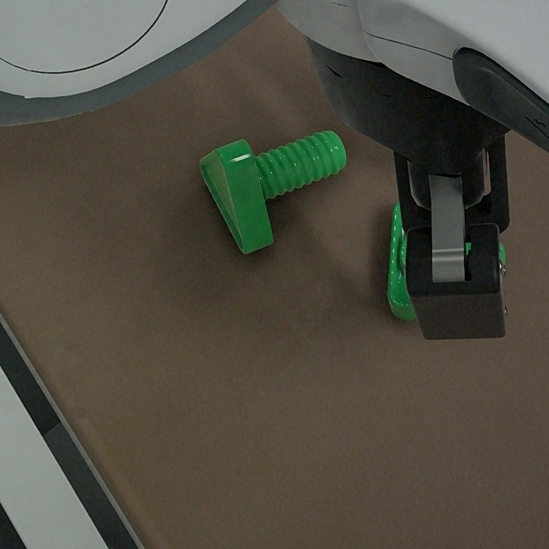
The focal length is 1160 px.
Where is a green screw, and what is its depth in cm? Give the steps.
Pixel: (221, 172)
Endpoints: (219, 208), (343, 146)
Apparent size = sqrt((343 - 219)^2 + (208 - 146)^2) = 139 px
Actual size ≈ 6.1 cm
Depth = focal length * actual size / apparent size = 1160 * 6.1 / 139 = 50.9 cm
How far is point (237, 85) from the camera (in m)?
0.546
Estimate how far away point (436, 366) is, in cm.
47.1
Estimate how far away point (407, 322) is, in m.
0.481
